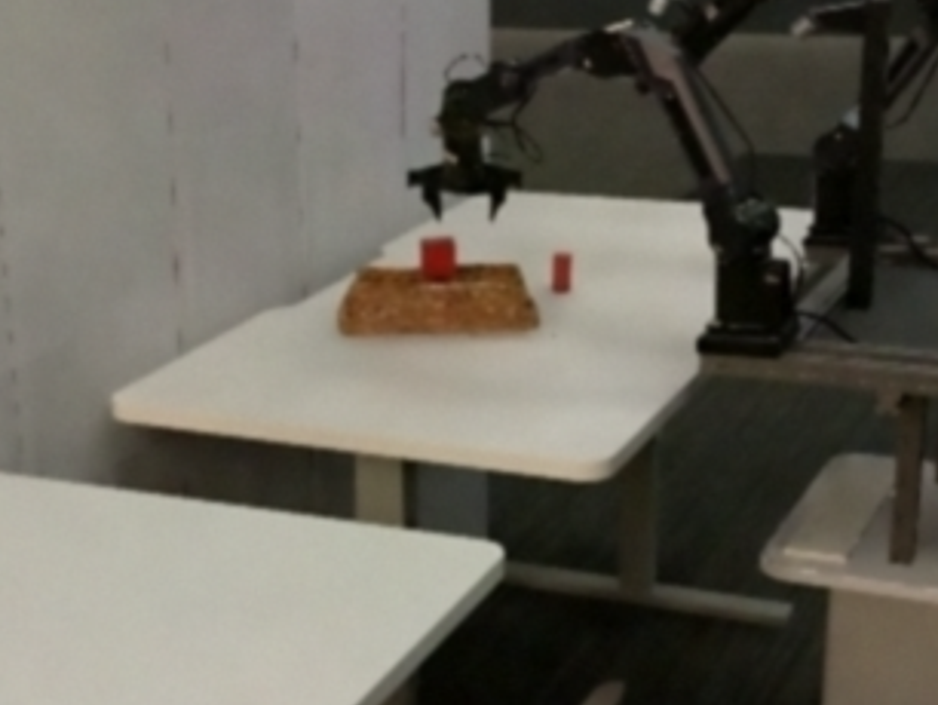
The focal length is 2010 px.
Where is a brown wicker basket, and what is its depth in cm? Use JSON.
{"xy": [504, 283], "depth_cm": 289.7}
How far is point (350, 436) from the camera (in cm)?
252.1
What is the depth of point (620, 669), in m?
3.561
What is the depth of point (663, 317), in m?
2.953
